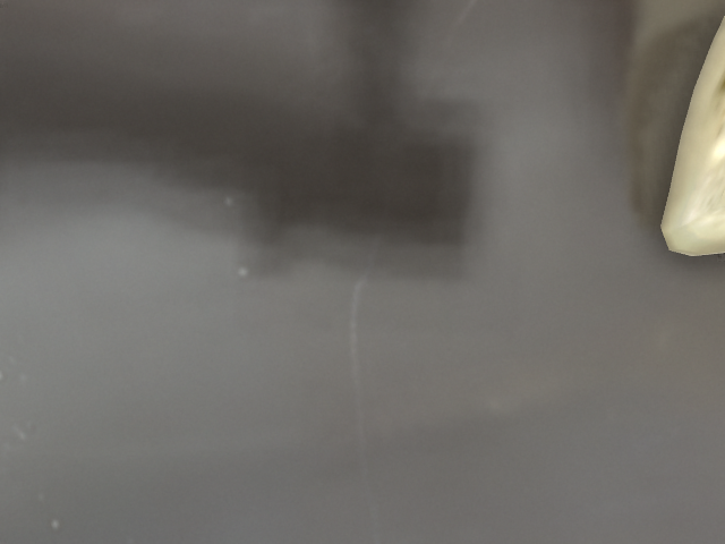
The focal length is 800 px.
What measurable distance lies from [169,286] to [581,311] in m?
0.11

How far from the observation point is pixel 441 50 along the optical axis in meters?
0.19

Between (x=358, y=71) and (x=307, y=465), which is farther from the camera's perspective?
(x=307, y=465)

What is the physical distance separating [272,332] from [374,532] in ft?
0.23

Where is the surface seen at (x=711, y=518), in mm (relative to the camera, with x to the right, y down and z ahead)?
(102, 72, 233)

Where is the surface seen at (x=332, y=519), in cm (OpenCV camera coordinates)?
(-0.9, 7.2, 23.3)

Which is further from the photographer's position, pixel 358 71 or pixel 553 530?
pixel 553 530

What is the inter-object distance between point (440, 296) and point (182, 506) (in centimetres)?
9.8

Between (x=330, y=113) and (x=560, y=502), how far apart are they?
129 mm

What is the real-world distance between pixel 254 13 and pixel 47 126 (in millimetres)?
60

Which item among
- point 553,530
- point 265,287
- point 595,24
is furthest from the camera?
point 553,530

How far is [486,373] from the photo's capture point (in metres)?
0.22

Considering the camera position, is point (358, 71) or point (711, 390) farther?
point (711, 390)

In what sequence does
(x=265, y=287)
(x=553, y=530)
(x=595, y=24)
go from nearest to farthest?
(x=595, y=24), (x=265, y=287), (x=553, y=530)

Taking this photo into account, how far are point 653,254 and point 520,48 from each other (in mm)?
64

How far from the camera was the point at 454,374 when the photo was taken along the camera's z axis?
0.22 m

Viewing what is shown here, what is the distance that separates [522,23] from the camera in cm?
19.2

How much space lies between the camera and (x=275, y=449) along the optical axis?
0.23 metres

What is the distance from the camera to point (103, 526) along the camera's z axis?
23.5 cm

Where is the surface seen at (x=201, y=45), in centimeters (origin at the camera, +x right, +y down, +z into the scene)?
(-3.9, -5.5, 19.4)

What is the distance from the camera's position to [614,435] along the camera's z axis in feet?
0.74

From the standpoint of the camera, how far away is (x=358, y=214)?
20.6 centimetres

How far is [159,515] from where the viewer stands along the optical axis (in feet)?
0.77
